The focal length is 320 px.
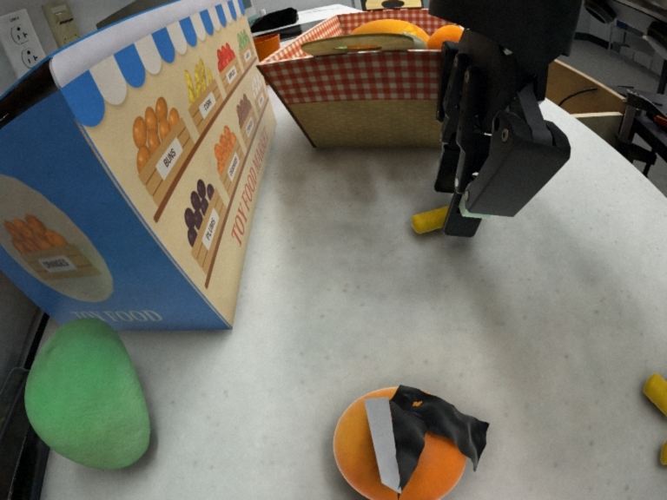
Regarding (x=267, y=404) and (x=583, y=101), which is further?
(x=583, y=101)

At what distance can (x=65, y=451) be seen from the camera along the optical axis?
3.68 inches

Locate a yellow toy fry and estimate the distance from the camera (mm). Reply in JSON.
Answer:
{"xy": [419, 221], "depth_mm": 208}

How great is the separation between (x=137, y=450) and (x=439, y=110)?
273 mm

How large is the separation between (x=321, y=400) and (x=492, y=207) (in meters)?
0.127

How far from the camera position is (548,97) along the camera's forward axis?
602mm

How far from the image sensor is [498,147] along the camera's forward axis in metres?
0.109

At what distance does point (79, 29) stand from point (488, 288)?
651 millimetres

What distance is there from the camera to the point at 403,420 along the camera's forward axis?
0.323ft

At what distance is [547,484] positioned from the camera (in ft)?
0.321

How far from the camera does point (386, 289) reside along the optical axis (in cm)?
19.1

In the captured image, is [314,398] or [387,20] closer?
[314,398]

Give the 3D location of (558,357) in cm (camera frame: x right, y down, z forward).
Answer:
(12.1, 5.7, 13.8)

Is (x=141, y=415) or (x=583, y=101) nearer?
(x=141, y=415)

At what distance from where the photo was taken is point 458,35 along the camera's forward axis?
0.226m

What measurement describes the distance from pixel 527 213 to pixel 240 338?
8.53 inches

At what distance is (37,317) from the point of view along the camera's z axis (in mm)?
228

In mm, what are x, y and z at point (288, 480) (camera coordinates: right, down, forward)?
(-21, 110, 126)
